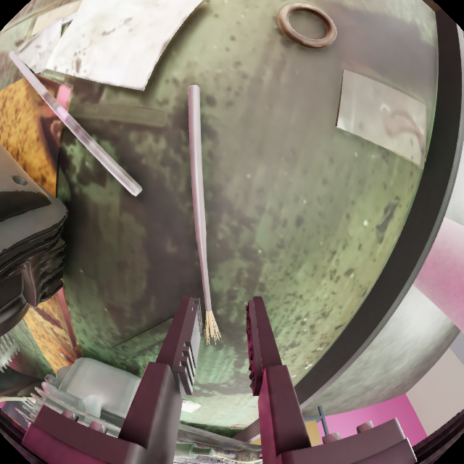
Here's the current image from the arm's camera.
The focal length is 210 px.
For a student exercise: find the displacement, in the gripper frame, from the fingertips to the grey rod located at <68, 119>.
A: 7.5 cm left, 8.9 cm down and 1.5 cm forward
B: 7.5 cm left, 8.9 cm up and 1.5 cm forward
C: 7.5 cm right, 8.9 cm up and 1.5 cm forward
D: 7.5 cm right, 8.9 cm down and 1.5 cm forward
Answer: B
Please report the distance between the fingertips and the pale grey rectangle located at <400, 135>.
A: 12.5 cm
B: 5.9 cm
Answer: A
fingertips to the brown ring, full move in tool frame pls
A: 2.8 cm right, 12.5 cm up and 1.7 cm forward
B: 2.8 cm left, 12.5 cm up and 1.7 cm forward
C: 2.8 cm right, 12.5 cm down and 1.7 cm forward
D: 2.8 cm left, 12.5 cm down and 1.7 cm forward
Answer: A
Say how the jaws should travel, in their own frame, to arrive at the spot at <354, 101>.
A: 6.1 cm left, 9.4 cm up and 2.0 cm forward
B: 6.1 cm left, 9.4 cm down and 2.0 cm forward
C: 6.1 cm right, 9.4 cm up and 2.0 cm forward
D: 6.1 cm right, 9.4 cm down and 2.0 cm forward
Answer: C
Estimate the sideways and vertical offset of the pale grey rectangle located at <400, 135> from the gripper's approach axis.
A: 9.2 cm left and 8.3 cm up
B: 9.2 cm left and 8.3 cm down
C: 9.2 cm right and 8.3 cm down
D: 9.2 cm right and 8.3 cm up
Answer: D
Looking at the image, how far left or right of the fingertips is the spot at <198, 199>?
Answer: 1.0 cm left
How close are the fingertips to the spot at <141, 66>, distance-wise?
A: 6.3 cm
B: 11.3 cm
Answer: B
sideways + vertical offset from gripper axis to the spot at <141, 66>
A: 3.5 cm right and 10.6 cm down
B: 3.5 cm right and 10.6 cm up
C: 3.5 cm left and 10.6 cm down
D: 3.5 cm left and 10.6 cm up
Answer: D
